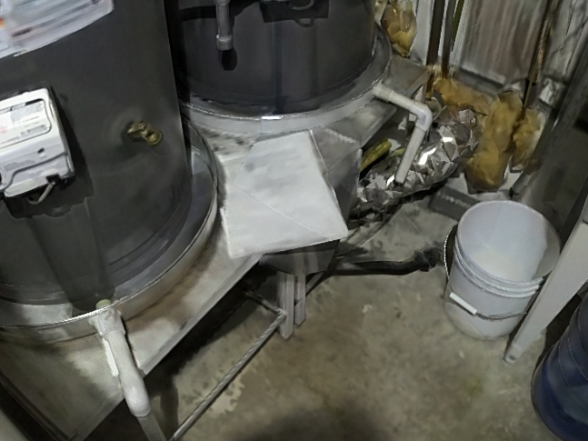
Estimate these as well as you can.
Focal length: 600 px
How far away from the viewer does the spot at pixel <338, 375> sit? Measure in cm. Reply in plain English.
The spot at pixel <338, 375> is at a depth of 131.7 centimetres.

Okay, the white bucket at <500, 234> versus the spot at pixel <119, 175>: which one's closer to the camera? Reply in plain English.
Looking at the white bucket at <500, 234> and the spot at pixel <119, 175>, what sits nearer the lens is the spot at pixel <119, 175>.

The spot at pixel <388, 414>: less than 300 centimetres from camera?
Yes.

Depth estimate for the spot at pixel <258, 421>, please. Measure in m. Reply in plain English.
From where the picture was taken, the spot at pixel <258, 421> is about 1.238 metres away.

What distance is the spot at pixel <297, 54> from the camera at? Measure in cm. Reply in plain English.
In this image, the depth of the spot at pixel <297, 54> is roughly 115.8 centimetres.

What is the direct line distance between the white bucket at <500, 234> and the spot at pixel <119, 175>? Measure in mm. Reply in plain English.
A straight line from the white bucket at <500, 234> to the spot at pixel <119, 175> would be 950 millimetres long.

